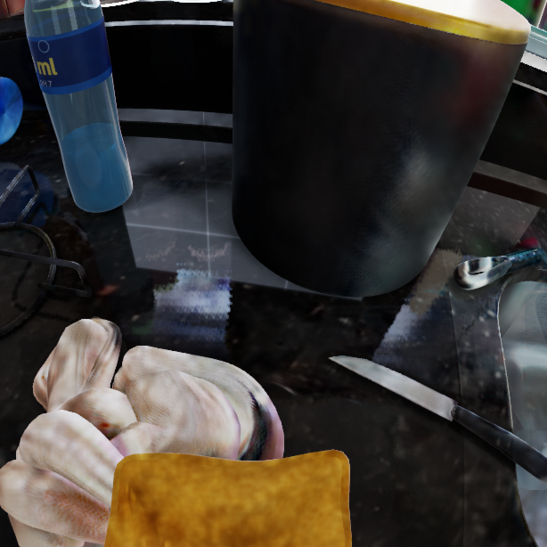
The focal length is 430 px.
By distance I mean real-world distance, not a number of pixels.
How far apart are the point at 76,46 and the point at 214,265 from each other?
0.197m

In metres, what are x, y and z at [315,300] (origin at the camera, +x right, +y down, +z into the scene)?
(0.032, 0.020, 0.322)

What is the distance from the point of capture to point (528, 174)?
1.470 ft

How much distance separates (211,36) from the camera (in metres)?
0.376

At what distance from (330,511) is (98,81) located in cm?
30.3

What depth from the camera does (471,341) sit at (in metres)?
0.313

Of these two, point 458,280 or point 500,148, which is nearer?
point 458,280

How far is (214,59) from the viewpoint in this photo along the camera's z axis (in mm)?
396

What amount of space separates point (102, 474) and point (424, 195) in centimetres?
23.0

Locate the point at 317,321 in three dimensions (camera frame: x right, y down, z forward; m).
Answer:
(0.033, 0.035, 0.310)

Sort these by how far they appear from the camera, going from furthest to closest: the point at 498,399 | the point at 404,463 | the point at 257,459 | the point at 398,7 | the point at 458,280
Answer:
the point at 458,280 → the point at 498,399 → the point at 404,463 → the point at 257,459 → the point at 398,7

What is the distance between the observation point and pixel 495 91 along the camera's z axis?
0.201m

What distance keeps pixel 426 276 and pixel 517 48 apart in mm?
207

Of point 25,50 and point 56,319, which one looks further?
point 25,50

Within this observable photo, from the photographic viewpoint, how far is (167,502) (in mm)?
107

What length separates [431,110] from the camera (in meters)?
0.199

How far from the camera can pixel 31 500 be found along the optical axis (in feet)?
0.453

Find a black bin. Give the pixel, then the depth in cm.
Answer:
(344, 130), 21.7 cm
